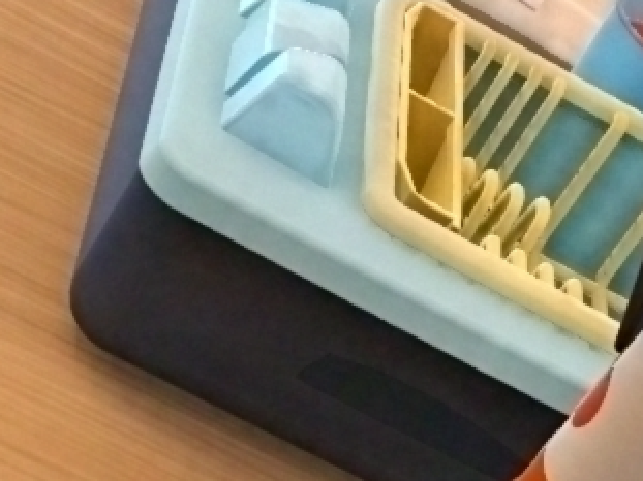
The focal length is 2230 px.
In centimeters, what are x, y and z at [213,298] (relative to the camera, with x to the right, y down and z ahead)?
(-2.8, 1.5, 58.6)

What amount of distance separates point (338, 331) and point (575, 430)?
0.126 metres

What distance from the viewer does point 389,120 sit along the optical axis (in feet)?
1.965

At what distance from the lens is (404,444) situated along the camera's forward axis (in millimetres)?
611

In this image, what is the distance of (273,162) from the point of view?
1.849ft

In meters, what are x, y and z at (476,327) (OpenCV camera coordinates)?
(0.039, 0.022, 0.558)

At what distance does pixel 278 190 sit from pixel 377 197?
28 millimetres

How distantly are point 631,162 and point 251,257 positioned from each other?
0.561ft

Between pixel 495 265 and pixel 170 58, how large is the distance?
0.331ft

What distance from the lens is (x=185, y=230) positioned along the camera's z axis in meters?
0.574

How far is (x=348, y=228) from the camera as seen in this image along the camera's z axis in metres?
0.559

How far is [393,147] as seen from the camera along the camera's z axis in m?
0.589

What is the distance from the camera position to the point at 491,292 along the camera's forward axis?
0.574m

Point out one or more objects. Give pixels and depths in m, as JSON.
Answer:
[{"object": "cylindrical container", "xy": [629, 477], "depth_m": 0.461}, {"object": "yellow dish rack", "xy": [410, 38], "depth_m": 0.645}]

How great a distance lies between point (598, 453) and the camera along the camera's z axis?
466mm
